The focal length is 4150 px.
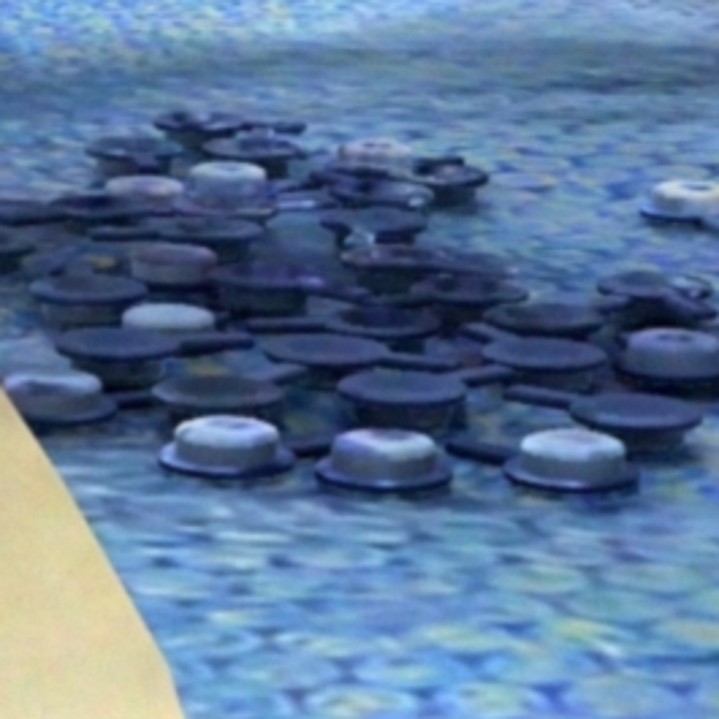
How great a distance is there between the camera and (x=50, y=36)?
0.786 m

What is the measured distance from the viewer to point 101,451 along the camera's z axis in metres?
0.476

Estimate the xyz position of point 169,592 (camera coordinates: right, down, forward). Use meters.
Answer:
(-0.019, 0.024, 0.420)

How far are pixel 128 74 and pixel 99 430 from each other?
27.2 centimetres

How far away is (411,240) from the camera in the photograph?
1.942 ft

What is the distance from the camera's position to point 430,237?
1.998 ft

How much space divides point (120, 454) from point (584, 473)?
0.054 m

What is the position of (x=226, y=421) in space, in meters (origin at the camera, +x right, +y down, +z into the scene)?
(-0.015, 0.007, 0.471)

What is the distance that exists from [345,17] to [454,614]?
42.0 centimetres

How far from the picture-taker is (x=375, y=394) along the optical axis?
487mm

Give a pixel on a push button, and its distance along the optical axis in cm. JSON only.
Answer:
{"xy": [253, 454], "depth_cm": 46.5}

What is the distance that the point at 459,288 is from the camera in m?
0.552

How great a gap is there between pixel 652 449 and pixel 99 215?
5.34 inches

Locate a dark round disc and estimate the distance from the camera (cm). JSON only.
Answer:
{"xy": [636, 427], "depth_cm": 47.6}

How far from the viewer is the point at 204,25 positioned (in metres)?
0.807

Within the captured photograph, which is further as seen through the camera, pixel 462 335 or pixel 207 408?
pixel 462 335

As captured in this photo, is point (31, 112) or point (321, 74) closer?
point (31, 112)

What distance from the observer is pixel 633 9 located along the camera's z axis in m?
0.853

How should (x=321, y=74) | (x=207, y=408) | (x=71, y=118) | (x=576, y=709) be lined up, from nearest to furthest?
(x=576, y=709) → (x=207, y=408) → (x=71, y=118) → (x=321, y=74)
